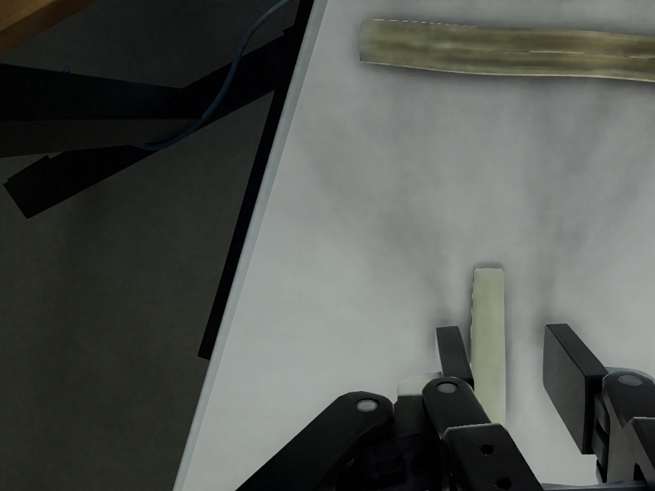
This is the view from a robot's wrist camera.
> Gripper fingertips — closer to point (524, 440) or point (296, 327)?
point (524, 440)
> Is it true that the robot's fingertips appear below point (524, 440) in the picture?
no
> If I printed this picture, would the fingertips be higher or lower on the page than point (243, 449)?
higher
